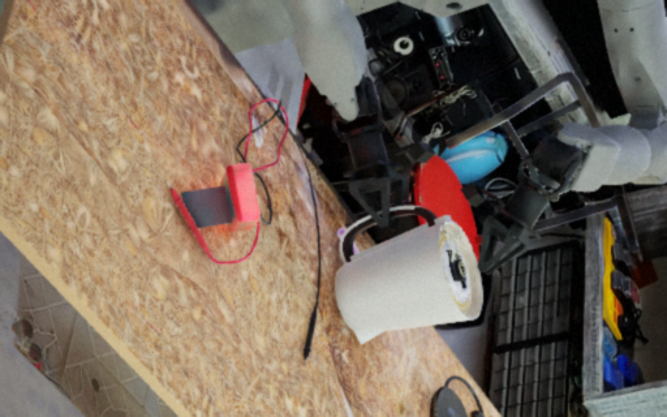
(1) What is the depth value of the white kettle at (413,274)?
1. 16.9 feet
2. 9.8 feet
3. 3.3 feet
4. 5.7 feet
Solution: 2. 9.8 feet
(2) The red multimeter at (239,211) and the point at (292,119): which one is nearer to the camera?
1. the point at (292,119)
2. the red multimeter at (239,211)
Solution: 2. the red multimeter at (239,211)
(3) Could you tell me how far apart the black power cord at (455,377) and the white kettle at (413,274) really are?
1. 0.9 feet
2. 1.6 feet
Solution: 2. 1.6 feet
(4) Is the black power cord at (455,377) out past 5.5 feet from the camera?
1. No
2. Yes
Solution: 2. Yes
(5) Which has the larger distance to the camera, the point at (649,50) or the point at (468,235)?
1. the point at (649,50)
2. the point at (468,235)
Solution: 2. the point at (468,235)
